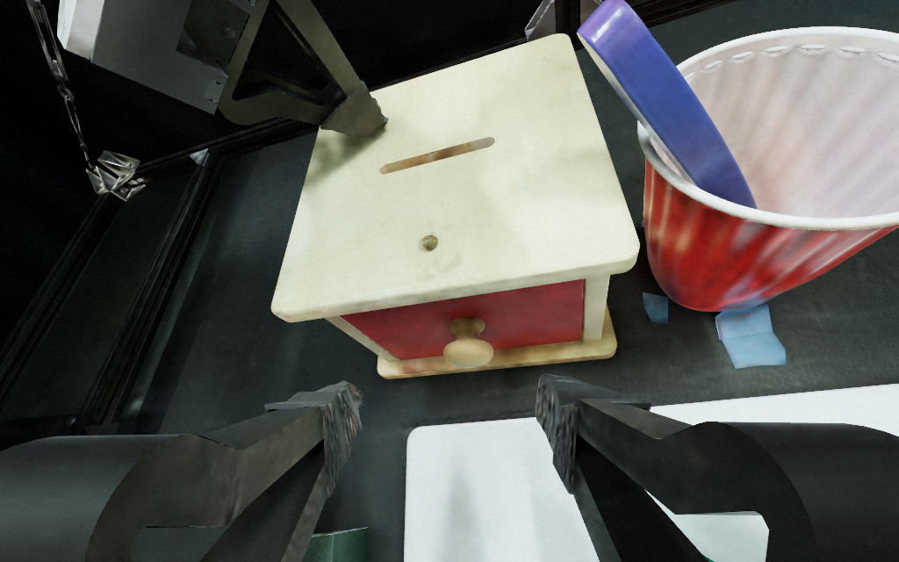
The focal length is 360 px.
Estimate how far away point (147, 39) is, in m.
0.07
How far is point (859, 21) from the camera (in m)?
0.28
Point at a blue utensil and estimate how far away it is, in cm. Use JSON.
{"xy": [643, 84], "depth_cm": 10.4}
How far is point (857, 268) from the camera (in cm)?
19.4
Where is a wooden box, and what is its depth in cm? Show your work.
Pixel: (445, 194)
Edges: (274, 292), (619, 183)
Apparent span = sqrt((619 - 274)^2 + (292 - 183)^2) = 362 px
Real span: about 15.0 cm
Depth = focal length * real span / apparent span = 360 * 15.0 / 362 = 14.9 cm
